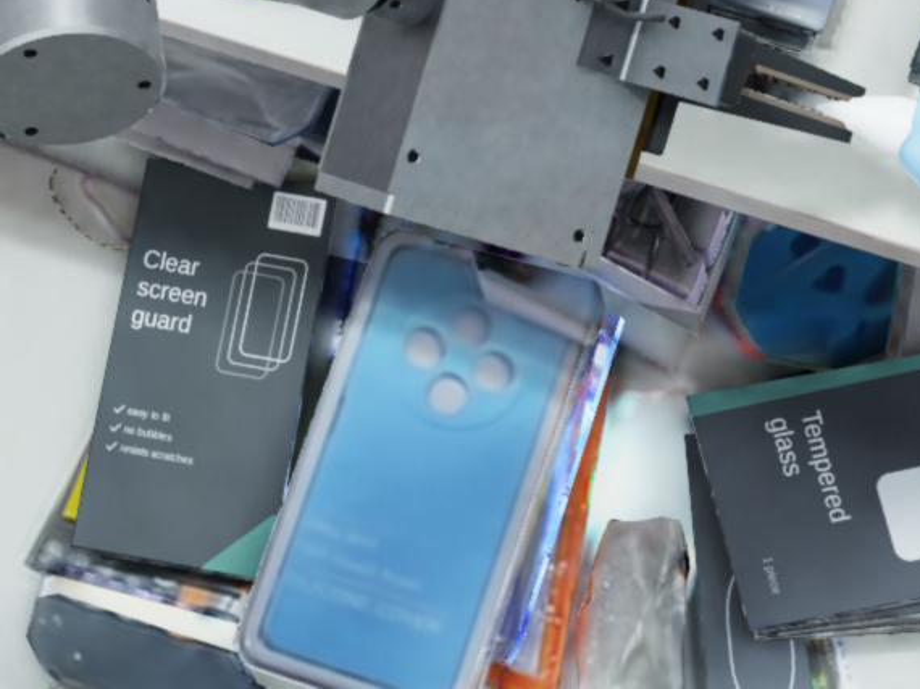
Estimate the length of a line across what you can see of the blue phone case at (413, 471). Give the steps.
True size ≈ 10.3 cm
Endpoints: (306, 435), (537, 513)
Apparent size = sqrt((537 - 306)^2 + (513 - 435)^2) = 244 px
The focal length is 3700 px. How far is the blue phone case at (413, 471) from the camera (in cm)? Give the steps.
Distance from the camera = focal length * true size / apparent size = 3700 * 10.3 / 244 = 156.2 cm
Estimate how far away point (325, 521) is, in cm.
153.9
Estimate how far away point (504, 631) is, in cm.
153.6
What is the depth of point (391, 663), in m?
1.52
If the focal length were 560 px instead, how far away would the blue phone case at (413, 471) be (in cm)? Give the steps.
Distance from the camera = focal length * true size / apparent size = 560 * 10.3 / 244 = 23.6 cm
